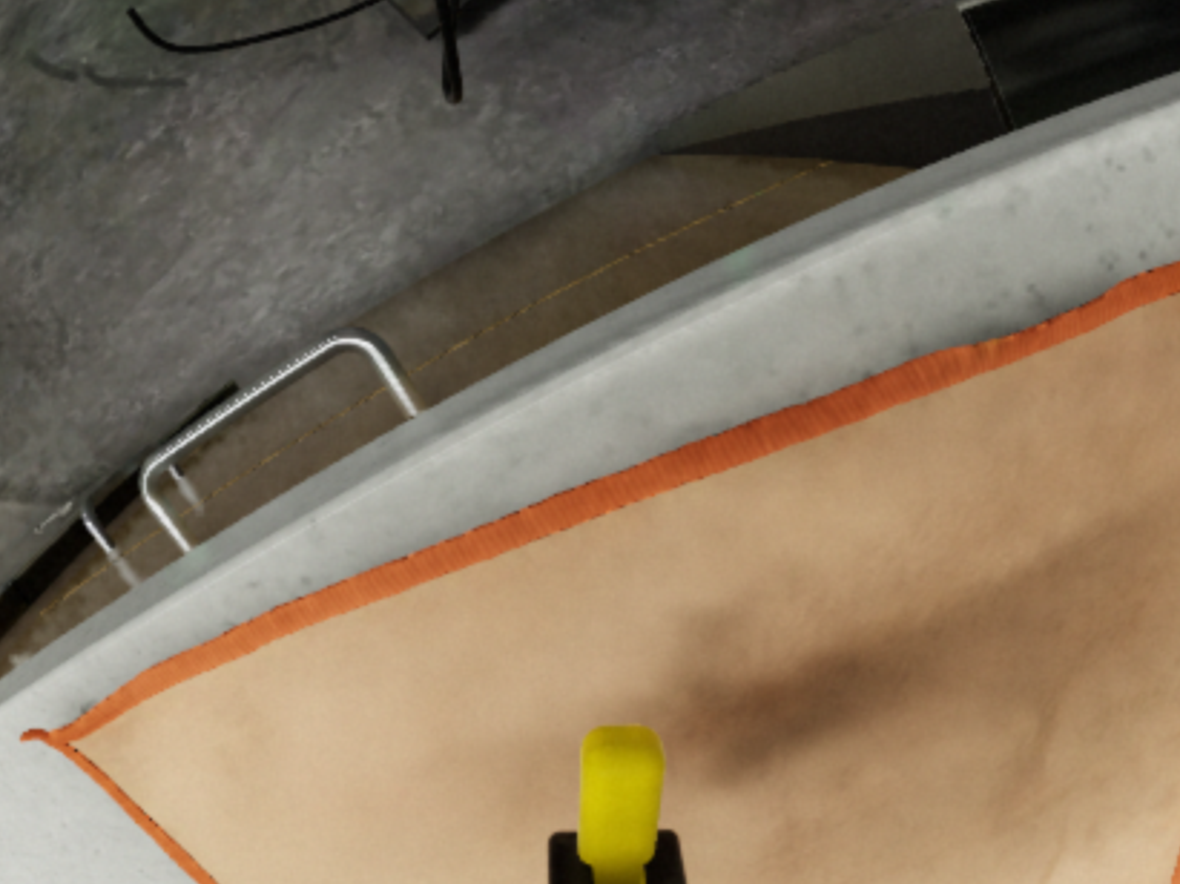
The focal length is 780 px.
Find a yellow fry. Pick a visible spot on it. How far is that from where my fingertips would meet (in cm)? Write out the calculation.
Where the fingertips would meet: at (610, 872), depth ≈ 12.1 cm
Yellow fry: at (624, 842), depth ≈ 10.5 cm
Ahead = object depth - fingertip depth = 10.5 - 12.1 = -1.6 cm
Right of the fingertips ≈ 0.0 cm
Down from the fingertips ≈ -1.1 cm
Distance = √(ahead² + right² + down²) = √((-1.6)² + 0.0² + (-1.1)²) = 1.9 cm
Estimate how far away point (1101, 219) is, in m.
0.104
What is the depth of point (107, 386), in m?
1.016
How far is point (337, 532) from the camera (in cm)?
13.7
